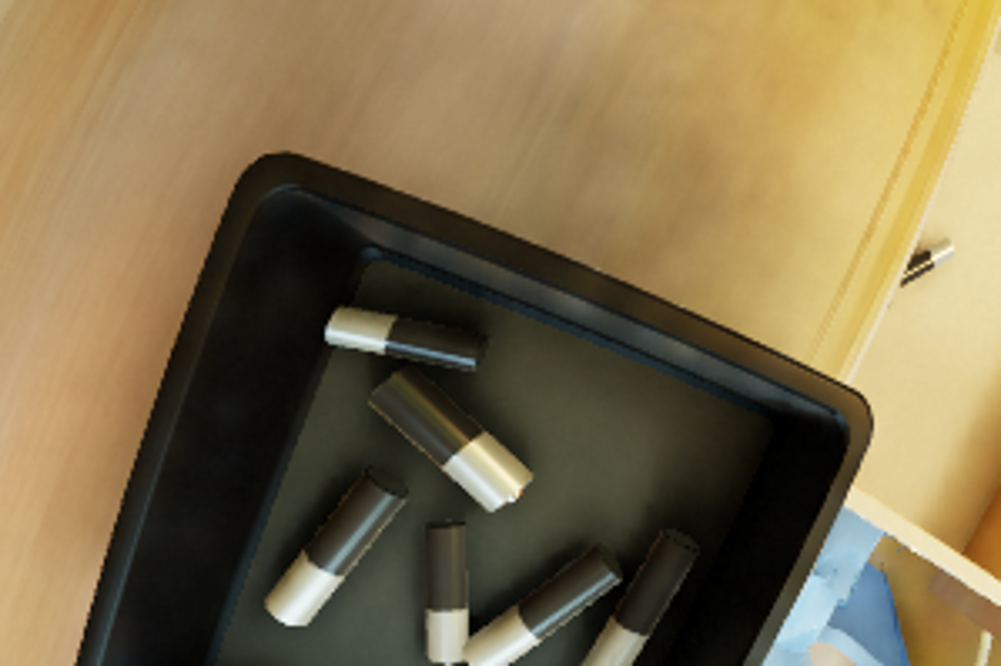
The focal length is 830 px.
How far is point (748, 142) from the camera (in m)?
0.220
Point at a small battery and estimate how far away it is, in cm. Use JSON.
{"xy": [446, 550], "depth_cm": 22.9}
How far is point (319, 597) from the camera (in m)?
0.229
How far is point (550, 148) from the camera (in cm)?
22.1
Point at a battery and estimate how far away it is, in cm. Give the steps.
Position in the image: (333, 540)
Edges: (279, 618), (393, 475)
Span in pixels = √((393 - 279)² + (618 - 475)²) = 183 px
True span ≈ 5.2 cm
Distance from the camera = focal length · true span / span in pixels = 830 · 5.2 / 183 = 23.6 cm
